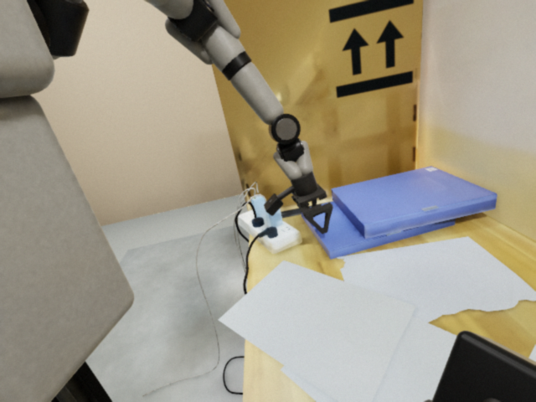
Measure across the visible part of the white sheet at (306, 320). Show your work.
True span ≈ 28.9 cm
Edges: (247, 293), (390, 359)
Span in pixels = sqrt((390 - 247)^2 + (359 - 293)^2) = 157 px
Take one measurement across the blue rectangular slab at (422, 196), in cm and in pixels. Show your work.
True span ≈ 32.7 cm
Edges: (344, 214), (475, 185)
Span in pixels = sqrt((475 - 344)^2 + (214 - 185)^2) = 134 px
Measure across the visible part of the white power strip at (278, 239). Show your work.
True span ≈ 9.3 cm
Edges: (267, 248), (296, 228)
Span in pixels = sqrt((296 - 267)^2 + (248 - 228)^2) = 35 px
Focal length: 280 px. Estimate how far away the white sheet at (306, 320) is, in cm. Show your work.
Distance from the camera = focal length * true span / span in pixels = 280 * 28.9 / 157 = 51.5 cm
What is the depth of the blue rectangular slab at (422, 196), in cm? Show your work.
Distance from the camera = focal length * true span / span in pixels = 280 * 32.7 / 134 = 68.3 cm
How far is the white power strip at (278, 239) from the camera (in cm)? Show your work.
Distance from the camera = focal length * true span / span in pixels = 280 * 9.3 / 35 = 74.4 cm
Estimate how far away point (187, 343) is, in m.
1.393
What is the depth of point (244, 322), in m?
0.532
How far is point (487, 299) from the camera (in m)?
0.471
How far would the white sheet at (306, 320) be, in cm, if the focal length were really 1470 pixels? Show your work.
Distance from the camera = focal length * true span / span in pixels = 1470 * 28.9 / 157 = 270.6 cm
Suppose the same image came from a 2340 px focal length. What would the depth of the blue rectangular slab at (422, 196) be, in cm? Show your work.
Distance from the camera = focal length * true span / span in pixels = 2340 * 32.7 / 134 = 571.0 cm
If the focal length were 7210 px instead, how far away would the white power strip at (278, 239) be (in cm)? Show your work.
Distance from the camera = focal length * true span / span in pixels = 7210 * 9.3 / 35 = 1915.8 cm
